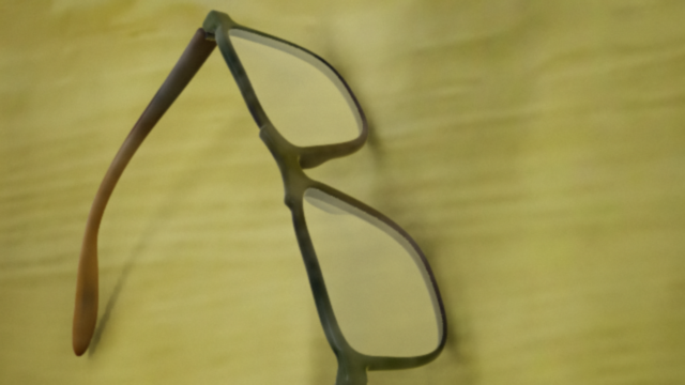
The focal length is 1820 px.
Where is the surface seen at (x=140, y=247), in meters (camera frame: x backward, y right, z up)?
(-0.590, -0.065, -0.018)

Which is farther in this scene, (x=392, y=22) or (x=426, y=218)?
(x=392, y=22)

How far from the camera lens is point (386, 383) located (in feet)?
1.586

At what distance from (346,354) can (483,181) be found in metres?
0.064

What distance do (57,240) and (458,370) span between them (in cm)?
21.3

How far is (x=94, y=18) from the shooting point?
2.127 feet

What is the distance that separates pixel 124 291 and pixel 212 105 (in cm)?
6.8

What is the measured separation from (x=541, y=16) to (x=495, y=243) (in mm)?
60

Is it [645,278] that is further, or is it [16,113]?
[16,113]

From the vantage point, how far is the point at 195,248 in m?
0.566

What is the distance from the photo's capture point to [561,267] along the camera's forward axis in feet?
1.460

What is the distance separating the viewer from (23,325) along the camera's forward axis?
0.635 metres

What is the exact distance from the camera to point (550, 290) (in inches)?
17.56

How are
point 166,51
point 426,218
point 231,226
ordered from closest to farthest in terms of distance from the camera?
point 426,218
point 231,226
point 166,51

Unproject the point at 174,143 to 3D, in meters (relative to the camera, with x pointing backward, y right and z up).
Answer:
(-0.589, -0.054, 0.016)

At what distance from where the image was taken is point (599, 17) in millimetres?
456

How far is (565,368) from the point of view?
1.430ft
